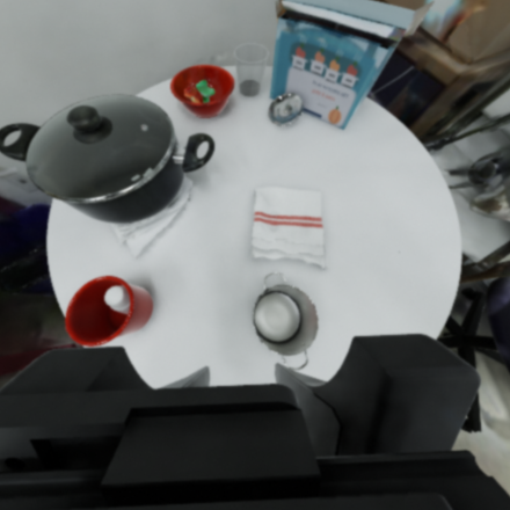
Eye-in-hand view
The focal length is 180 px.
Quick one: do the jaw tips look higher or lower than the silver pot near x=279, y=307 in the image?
Lower.
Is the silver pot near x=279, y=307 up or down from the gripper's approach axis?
Down.
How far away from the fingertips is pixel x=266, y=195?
330 millimetres.
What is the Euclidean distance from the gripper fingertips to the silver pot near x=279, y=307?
208 millimetres.
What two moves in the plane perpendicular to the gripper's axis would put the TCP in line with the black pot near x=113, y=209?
Left: 209 millimetres / up: 98 millimetres.
